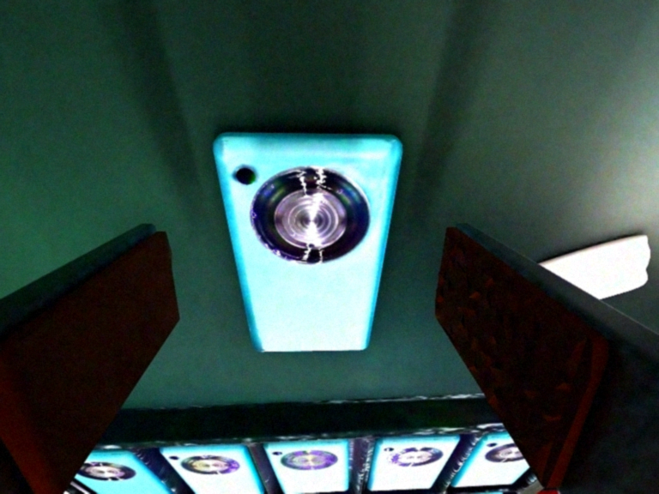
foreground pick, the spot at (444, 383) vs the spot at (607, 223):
The spot at (607, 223).
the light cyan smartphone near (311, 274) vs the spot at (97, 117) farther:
The light cyan smartphone near (311, 274).
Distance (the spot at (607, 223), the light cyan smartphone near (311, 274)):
0.11 m.
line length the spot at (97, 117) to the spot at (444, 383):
0.21 m.
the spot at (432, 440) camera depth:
0.22 m.
